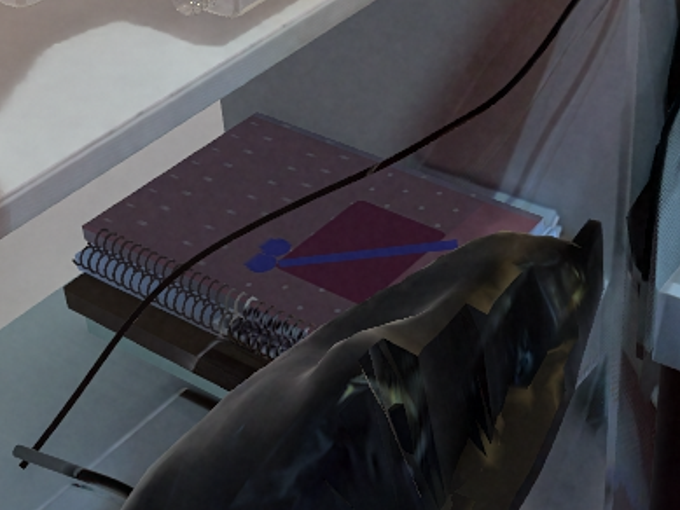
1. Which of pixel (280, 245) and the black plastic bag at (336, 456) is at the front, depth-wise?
black plastic bag at (336, 456)
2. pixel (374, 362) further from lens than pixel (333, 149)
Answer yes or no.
no
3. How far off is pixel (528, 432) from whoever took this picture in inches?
26.8
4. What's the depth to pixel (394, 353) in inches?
25.1
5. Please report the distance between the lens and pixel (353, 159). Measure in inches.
40.9
